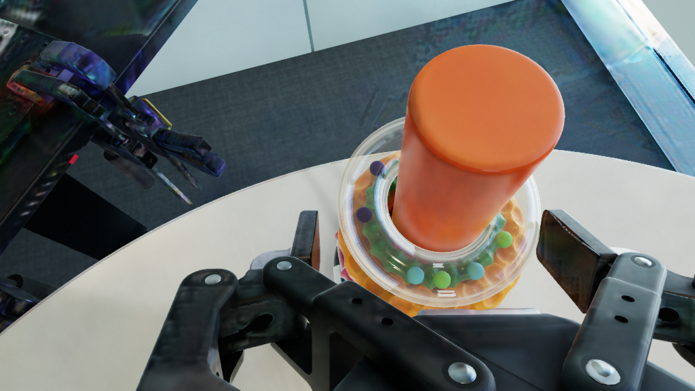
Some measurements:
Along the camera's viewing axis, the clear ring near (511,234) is six inches out.
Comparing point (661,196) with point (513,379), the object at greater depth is point (661,196).
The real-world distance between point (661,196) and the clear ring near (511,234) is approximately nine inches.
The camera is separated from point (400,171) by six inches.
